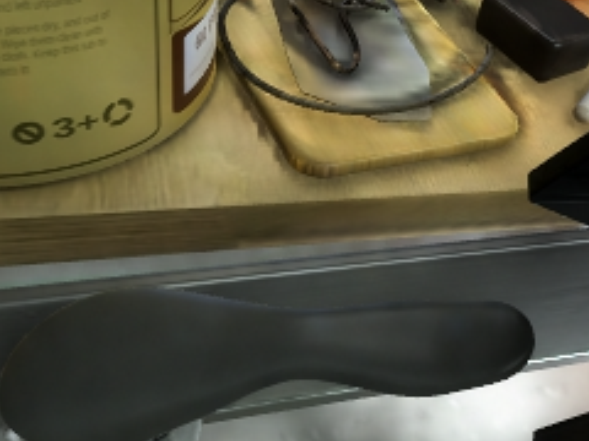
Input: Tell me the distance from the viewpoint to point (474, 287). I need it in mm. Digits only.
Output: 291
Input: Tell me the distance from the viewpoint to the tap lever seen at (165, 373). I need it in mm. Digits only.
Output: 190
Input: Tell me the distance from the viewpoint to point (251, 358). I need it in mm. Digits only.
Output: 189
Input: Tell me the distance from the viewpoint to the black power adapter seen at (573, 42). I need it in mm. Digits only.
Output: 435
